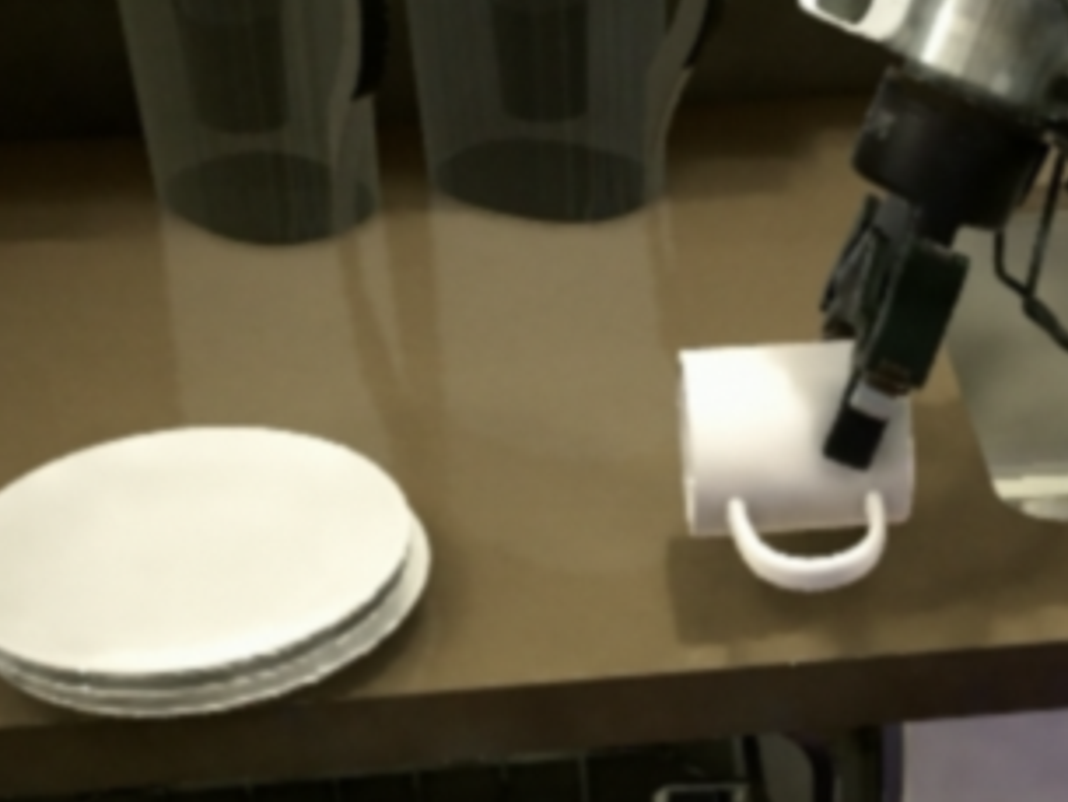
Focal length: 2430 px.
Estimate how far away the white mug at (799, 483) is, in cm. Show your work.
Physical size ≈ 11.2 cm
Endpoints: (790, 343), (806, 591)
Size in pixels = √((806 − 790)² + (591 − 343)²) = 249 px
Distance from the camera = focal length × physical size ÷ size in pixels = 2430 × 11.2 ÷ 249 = 109.3 cm
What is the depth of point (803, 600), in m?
1.11
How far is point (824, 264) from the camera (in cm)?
140.5
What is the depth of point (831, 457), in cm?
103.2
